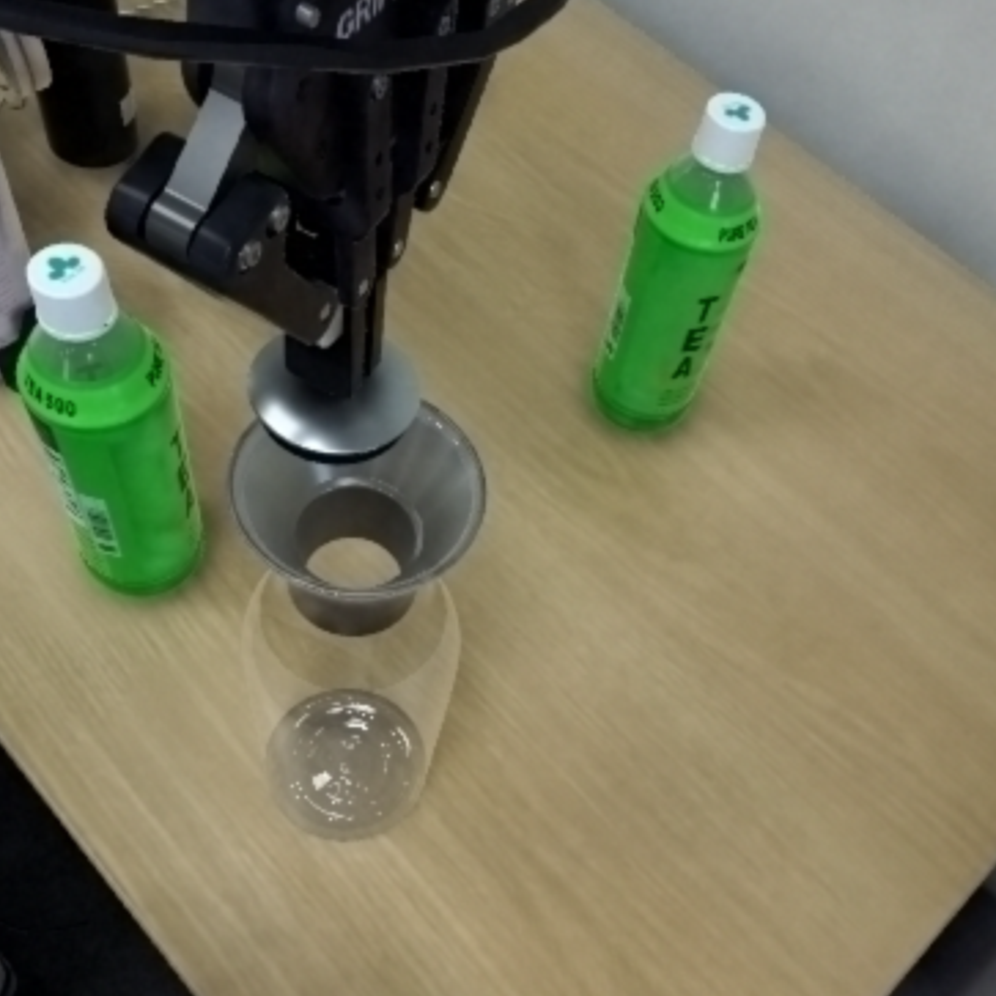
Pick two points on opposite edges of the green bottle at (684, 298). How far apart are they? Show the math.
Actual span ~ 6.6 cm
Endpoints: (620, 276), (727, 313)
Span in pixels = sqrt((727 - 620)**2 + (313 - 276)**2) = 113 px
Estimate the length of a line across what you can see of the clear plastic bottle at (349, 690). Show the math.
Actual span ~ 8.0 cm
Endpoints: (247, 682), (449, 699)
Span in pixels = sqrt((449 - 247)**2 + (699 - 682)**2) = 203 px
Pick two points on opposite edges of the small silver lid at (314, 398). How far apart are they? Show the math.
Actual span ~ 4.9 cm
Endpoints: (249, 397), (419, 402)
Span in pixels = sqrt((419 - 249)**2 + (402 - 397)**2) = 170 px
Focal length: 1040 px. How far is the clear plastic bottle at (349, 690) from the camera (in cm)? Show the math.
Distance from the camera = focal length * actual span / span in pixels = 1040 * 8.0 / 203 = 41.0 cm
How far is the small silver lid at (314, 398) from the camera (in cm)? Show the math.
Distance from the camera = focal length * actual span / span in pixels = 1040 * 4.9 / 170 = 30.0 cm
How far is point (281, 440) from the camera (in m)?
0.302
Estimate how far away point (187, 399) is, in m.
0.654
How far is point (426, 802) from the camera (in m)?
0.547
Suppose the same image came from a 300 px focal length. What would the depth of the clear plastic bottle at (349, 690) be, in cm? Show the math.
Distance from the camera = focal length * actual span / span in pixels = 300 * 8.0 / 203 = 11.8 cm
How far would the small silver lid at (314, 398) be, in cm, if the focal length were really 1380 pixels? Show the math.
Distance from the camera = focal length * actual span / span in pixels = 1380 * 4.9 / 170 = 39.8 cm
